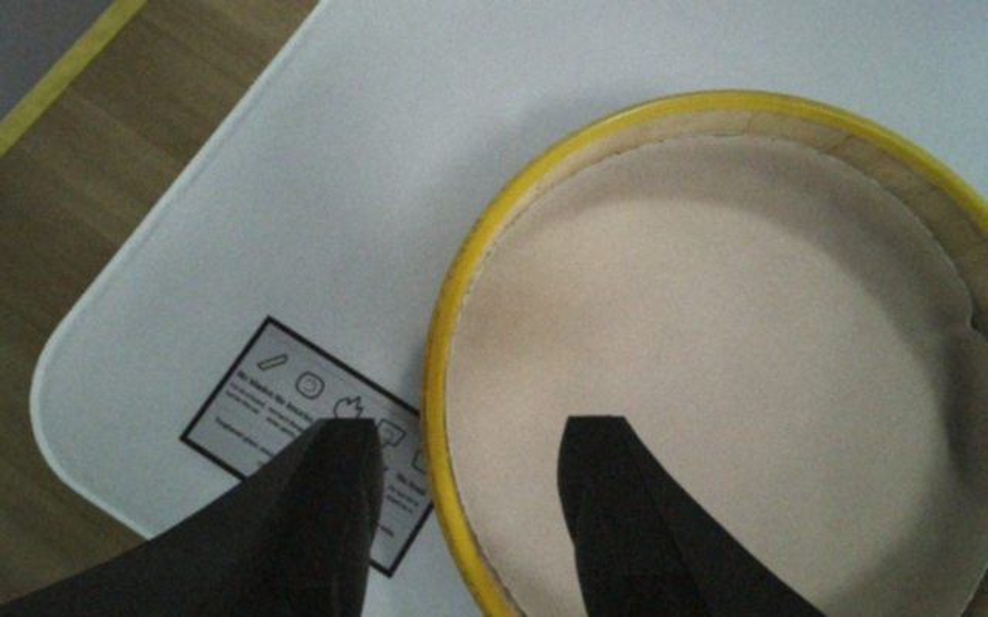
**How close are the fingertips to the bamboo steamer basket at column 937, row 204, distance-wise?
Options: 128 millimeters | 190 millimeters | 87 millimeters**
190 millimeters

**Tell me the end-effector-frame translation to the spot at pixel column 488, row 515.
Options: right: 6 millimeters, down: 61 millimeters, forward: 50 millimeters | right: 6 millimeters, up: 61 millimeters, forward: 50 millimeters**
right: 6 millimeters, down: 61 millimeters, forward: 50 millimeters

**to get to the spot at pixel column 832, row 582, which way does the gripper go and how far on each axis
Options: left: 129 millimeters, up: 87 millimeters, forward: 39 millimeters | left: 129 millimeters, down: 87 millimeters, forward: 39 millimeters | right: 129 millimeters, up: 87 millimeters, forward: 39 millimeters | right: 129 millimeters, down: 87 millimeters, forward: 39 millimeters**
right: 129 millimeters, down: 87 millimeters, forward: 39 millimeters

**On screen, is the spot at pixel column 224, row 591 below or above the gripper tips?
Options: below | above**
below

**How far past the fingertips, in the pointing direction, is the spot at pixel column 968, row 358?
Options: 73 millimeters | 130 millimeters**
73 millimeters

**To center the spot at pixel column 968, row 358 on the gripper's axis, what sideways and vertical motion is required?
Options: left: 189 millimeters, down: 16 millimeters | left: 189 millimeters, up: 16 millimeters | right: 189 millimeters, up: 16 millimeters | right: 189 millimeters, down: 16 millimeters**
right: 189 millimeters, down: 16 millimeters

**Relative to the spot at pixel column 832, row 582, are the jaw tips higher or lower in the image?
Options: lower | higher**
higher

